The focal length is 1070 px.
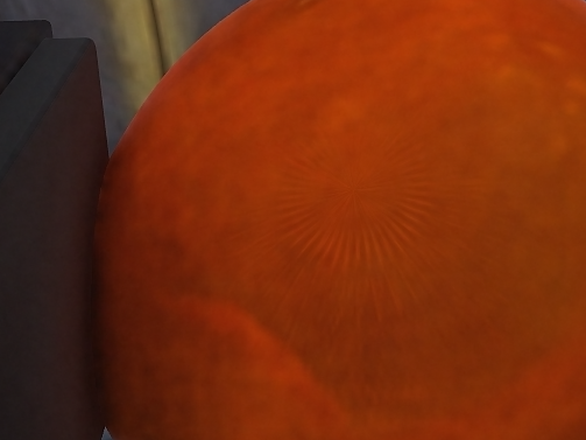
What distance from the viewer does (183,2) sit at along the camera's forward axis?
5.73 inches

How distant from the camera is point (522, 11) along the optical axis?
0.060 meters

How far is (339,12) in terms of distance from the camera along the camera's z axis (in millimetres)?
62

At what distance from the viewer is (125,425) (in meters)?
0.062

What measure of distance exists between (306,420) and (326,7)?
0.025 meters

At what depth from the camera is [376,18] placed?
6.1 cm

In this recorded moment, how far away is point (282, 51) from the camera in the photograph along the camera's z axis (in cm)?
6.1

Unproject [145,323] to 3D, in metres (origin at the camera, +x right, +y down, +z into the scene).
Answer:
(-0.008, 0.006, 0.058)

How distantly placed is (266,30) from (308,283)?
0.018 meters

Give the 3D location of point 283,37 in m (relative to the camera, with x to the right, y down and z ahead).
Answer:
(-0.001, -0.011, 0.062)

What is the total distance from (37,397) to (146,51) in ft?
0.322

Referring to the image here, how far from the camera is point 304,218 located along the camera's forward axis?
0.179ft

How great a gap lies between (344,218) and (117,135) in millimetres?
95

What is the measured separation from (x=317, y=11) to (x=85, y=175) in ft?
0.055

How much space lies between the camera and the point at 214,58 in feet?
0.212

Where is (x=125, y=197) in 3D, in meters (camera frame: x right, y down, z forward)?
(-0.010, -0.001, 0.063)

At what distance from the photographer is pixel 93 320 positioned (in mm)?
64
